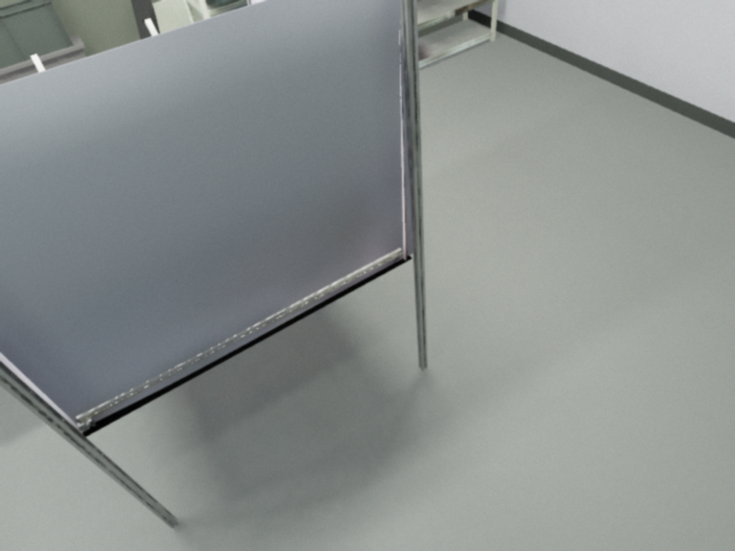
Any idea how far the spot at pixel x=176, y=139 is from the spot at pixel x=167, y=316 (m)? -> around 0.55 m
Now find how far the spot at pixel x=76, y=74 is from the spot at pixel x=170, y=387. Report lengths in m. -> around 1.00 m
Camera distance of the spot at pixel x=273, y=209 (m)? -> around 1.49 m
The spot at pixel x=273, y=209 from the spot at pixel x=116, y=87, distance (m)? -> around 0.52 m
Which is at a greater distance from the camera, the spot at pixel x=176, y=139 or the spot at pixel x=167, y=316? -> the spot at pixel x=167, y=316
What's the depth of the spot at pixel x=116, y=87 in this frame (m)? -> around 1.08 m
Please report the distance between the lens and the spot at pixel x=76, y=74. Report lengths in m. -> around 1.03 m
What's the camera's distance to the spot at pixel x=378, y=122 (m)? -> around 1.50 m
